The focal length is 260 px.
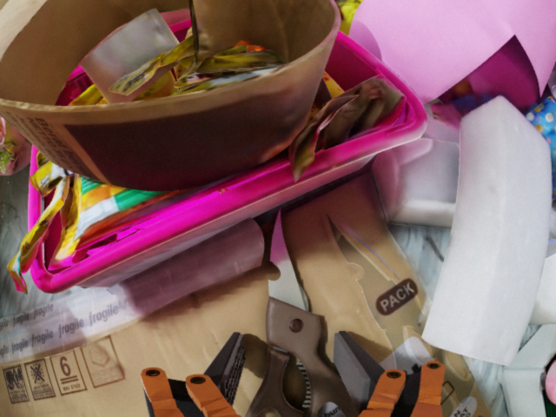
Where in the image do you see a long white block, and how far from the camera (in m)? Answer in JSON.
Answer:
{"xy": [517, 194], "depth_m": 0.113}

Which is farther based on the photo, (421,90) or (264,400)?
(421,90)

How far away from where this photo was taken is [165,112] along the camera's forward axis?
0.07 metres

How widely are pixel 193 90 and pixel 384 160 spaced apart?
14.6cm

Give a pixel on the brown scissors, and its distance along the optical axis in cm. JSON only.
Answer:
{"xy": [298, 340], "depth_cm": 14.9}

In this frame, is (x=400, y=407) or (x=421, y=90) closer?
(x=400, y=407)

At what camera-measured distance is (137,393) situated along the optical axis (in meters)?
0.14

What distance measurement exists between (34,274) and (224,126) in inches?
5.59

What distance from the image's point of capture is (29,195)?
0.414ft

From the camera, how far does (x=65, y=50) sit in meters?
0.12

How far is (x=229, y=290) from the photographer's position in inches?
6.82

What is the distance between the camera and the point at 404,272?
0.576 feet

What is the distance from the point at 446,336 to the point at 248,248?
5.66 inches

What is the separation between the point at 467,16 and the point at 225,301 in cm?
25.4

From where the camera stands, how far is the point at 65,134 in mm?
73

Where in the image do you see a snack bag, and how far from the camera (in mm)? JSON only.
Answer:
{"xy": [98, 203], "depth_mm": 111}

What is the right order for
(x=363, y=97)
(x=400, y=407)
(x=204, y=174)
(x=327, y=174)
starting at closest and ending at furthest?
1. (x=400, y=407)
2. (x=204, y=174)
3. (x=363, y=97)
4. (x=327, y=174)

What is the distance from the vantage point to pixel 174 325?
0.16 m

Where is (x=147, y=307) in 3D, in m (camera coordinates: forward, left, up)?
(0.164, 0.094, -0.071)

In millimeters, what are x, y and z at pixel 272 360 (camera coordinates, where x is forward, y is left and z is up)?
(144, 4, -94)
